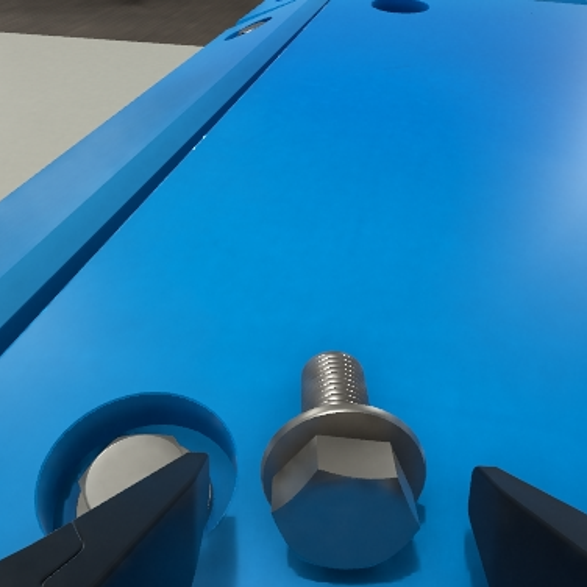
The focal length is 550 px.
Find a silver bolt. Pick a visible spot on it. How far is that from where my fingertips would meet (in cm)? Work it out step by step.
Where the fingertips would meet: pixel (338, 485), depth ~ 10.6 cm
Silver bolt: pixel (353, 500), depth ~ 9.6 cm
Ahead = object depth - fingertip depth = 9.6 - 10.6 = -1.0 cm
Right of the fingertips ~ 0.2 cm
Down from the fingertips ~ -0.1 cm
Distance = sqrt(ahead**2 + right**2 + down**2) = sqrt((-1.0)**2 + 0.2**2 + (-0.1)**2) = 1.0 cm
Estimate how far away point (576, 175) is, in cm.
23.3
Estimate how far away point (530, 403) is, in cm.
14.3
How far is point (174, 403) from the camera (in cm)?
14.7
